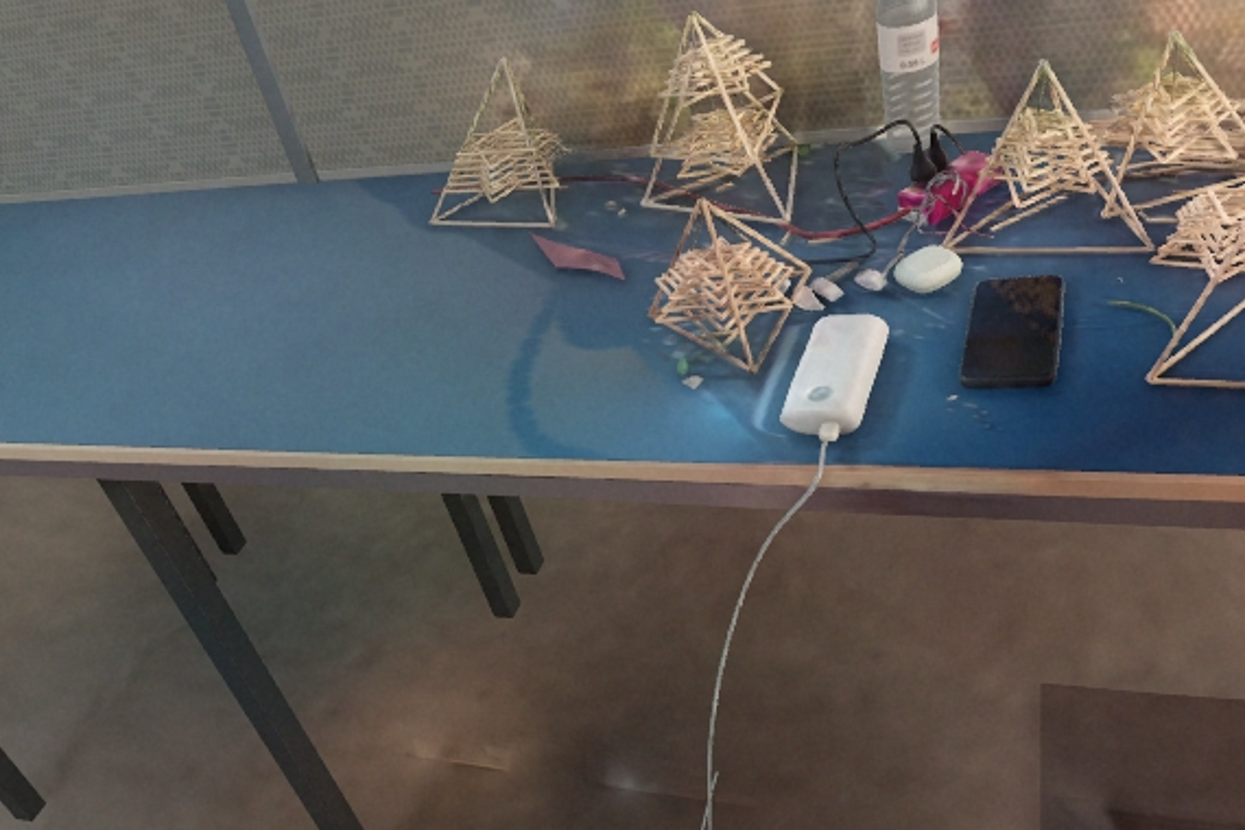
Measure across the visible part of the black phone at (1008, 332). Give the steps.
True size ~ 8.3 cm
Edge pixels: (965, 332), (1061, 332)
Size in the image = 1061 - 965 = 96 px
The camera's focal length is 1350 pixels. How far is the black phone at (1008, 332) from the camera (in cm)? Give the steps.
Depth = focal length * true size / size in the image = 1350 * 8.3 / 96 = 116.7 cm
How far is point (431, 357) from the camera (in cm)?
144.9
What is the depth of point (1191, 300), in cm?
120.4
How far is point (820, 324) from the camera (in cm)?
126.8
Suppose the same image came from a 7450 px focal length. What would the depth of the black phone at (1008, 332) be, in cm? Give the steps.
Depth = focal length * true size / size in the image = 7450 * 8.3 / 96 = 644.1 cm
